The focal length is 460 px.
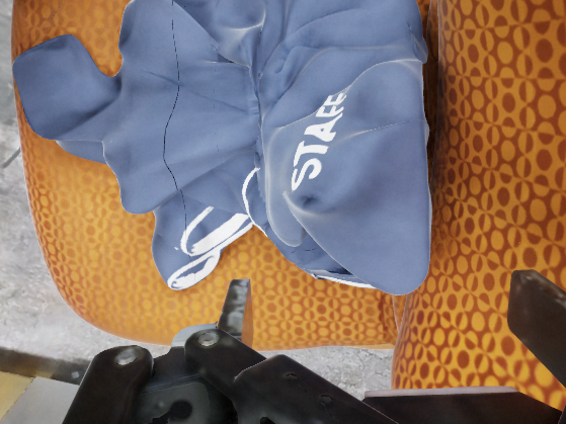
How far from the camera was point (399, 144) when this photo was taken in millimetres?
266

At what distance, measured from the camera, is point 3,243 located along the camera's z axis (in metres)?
1.076

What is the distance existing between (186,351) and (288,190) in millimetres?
178

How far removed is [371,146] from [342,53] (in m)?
0.143

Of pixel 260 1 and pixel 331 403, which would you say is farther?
pixel 260 1

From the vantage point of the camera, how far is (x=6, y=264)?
1091mm

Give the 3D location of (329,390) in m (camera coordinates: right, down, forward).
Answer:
(0.008, 0.032, 0.082)

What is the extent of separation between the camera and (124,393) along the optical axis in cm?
9.1

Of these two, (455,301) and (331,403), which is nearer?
(331,403)

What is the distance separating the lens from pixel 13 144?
1009 mm

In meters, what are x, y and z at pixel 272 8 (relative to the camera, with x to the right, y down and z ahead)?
(-0.009, -0.176, 0.403)

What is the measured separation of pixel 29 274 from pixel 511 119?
112.7 centimetres

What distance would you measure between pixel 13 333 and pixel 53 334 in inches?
3.99

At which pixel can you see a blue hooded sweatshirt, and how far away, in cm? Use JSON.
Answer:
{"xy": [280, 67], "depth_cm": 37.4}

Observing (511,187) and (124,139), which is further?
(124,139)

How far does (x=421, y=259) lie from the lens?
29.5 cm

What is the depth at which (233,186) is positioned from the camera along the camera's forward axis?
0.458m

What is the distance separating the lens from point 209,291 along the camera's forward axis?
552 mm
